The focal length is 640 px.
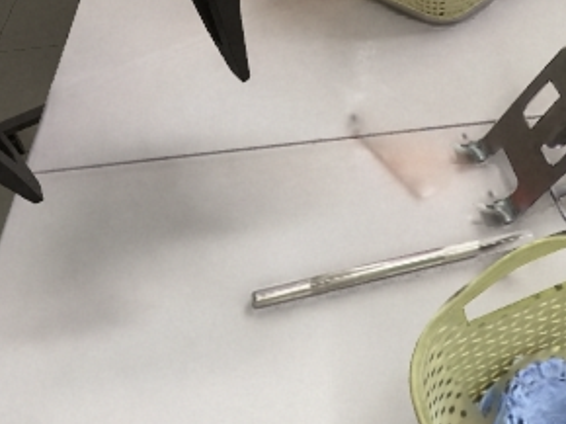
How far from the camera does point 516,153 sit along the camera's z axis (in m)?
0.335

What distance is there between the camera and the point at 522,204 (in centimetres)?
32.5

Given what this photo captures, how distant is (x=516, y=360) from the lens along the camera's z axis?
0.832 ft

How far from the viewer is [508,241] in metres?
0.317

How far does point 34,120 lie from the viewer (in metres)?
1.457

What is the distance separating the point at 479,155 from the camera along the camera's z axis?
0.357m
